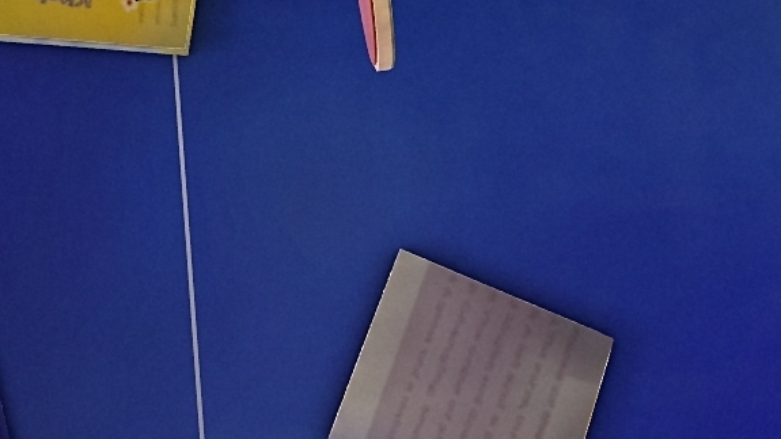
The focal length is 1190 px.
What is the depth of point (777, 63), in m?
1.07
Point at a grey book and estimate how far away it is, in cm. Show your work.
Position in the image: (465, 364)
Edges: (363, 345), (585, 438)
Span in the image = √((585 - 363)² + (438 - 345)²) = 241 px
Physical span ≈ 19.1 cm
Depth = focal length × physical span / span in the image = 1190 × 19.1 / 241 = 94.3 cm
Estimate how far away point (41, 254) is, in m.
1.04
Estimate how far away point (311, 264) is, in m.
1.03
